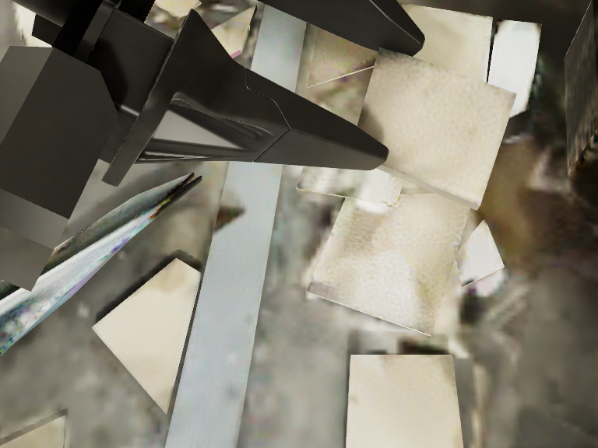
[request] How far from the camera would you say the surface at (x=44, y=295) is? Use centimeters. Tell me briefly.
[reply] Roughly 26.2 cm.
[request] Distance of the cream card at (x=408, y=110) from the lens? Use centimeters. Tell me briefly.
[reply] 23.8 cm from the camera.
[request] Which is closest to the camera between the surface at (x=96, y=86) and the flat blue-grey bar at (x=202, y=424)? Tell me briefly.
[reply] Closer: the surface at (x=96, y=86)
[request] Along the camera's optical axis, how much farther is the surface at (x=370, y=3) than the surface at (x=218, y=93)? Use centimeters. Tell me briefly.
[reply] Roughly 3.7 cm farther from the camera.
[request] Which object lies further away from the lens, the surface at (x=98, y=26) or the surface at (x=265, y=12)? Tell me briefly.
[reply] The surface at (x=265, y=12) lies farther out.
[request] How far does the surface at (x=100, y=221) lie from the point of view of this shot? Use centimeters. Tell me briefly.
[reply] 27.7 cm from the camera.
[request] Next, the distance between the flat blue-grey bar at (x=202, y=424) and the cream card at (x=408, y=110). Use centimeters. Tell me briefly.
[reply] I get 12.0 cm.
